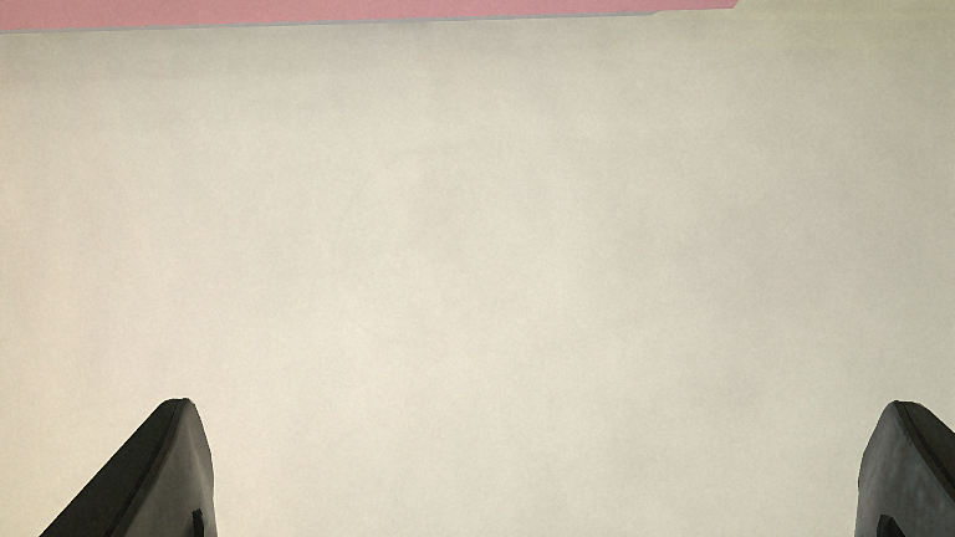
How far ahead, along the approach direction, is the spot at pixel [836, 382] from the gripper fingers (meters)?
0.236
left or right of the gripper, the spot at pixel [55, 276]?
left
Relative to the hand, does the spot at pixel [836, 382] fall on the left or right?
right
Moving forward 0.18 meters along where it's aimed, does the hand stay short of the spot at pixel [388, 98]? Write 1 for yes and 0 for no.
1
What's the along-axis gap between the gripper tips and the spot at pixel [55, 276] (meters)?
0.264
